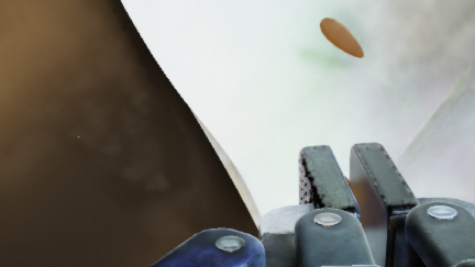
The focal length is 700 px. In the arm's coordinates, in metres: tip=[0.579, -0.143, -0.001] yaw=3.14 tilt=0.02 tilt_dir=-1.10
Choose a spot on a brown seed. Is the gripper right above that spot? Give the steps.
Brown seed: at (332, 26)
Where the gripper would land: (303, 95)
Error right in the picture ≈ 0.008 m
Error up in the picture ≈ 0.023 m
Picture right, in the arm's axes = (cos(yaw), sin(yaw)) = (cos(3.14), sin(3.14)) = (-1.000, 0.002)
Picture up, in the arm's axes = (-sin(yaw), cos(yaw)) = (-0.002, -1.000)
Move = error right · picture right + error up · picture up = 0.008 · (-1.000, 0.002) + 0.023 · (-0.002, -1.000) = (-0.008, -0.023) m
Goal = tip + move = (0.579, -0.143) + (-0.008, -0.023) = (0.571, -0.166) m
Distance to move = √((-0.008)² + (-0.023)²) = 0.024 m
Lined up (within 0.02 m)? 0.024 ≥ 0.02, so no
